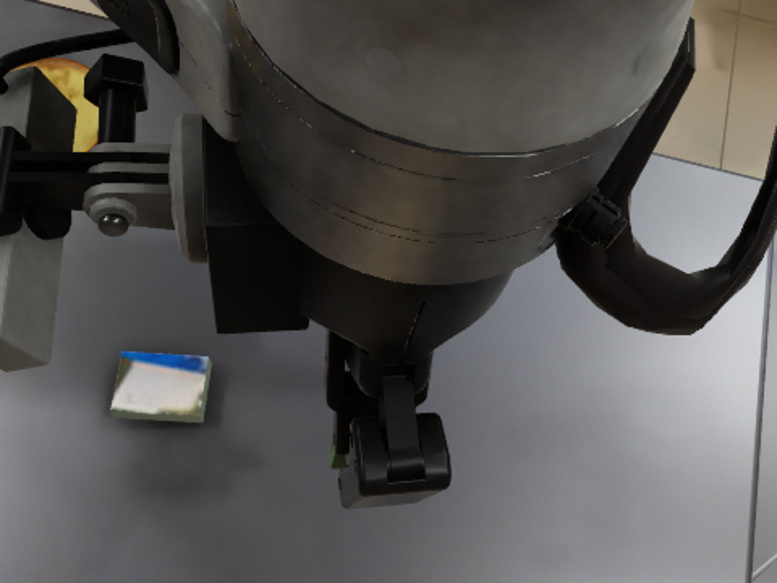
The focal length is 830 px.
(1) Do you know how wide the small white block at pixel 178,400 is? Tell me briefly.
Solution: Around 0.050 meters across.
